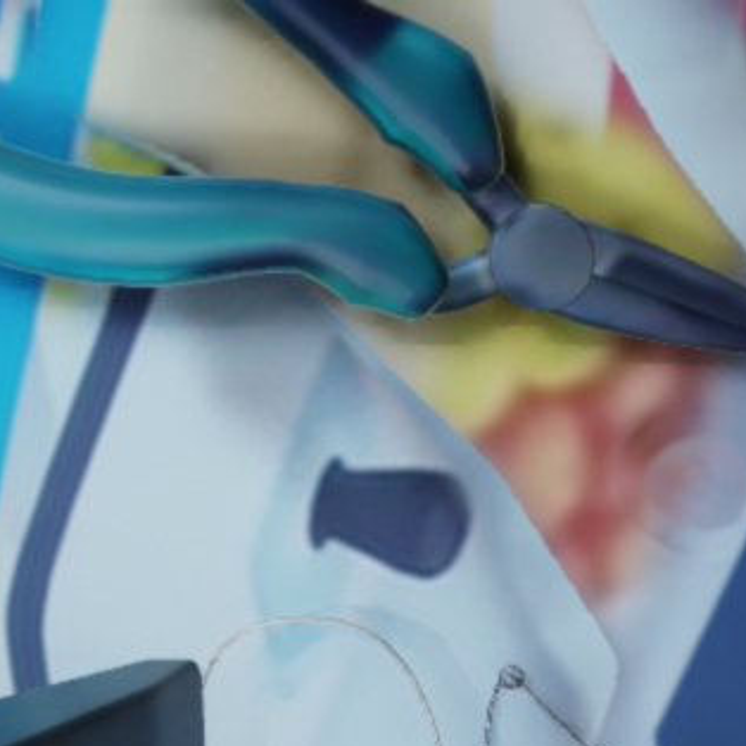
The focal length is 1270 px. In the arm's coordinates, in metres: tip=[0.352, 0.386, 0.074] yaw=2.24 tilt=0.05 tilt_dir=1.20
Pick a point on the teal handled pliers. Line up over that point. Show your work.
Teal handled pliers: pixel (127, 229)
Where the gripper would land: (515, 468)
Offset right in the picture ≈ -0.053 m
Offset up in the picture ≈ 0.037 m
Picture right, in the arm's axes = (cos(yaw), sin(yaw)) = (cos(2.24), sin(2.24)) = (-0.620, 0.784)
Picture up, in the arm's axes = (-sin(yaw), cos(yaw)) = (-0.784, -0.620)
Move = offset right * picture right + offset up * picture up = -0.053 * (-0.620, 0.784) + 0.037 * (-0.784, -0.620) = (0.004, -0.064) m
Target = tip + move = (0.352, 0.386) + (0.004, -0.064) = (0.356, 0.322) m
Distance to move = sqrt(0.004^2 + (-0.064)^2) = 0.064 m
Lined up before the move (within 0.02 m)? 0.064 >= 0.02, so no
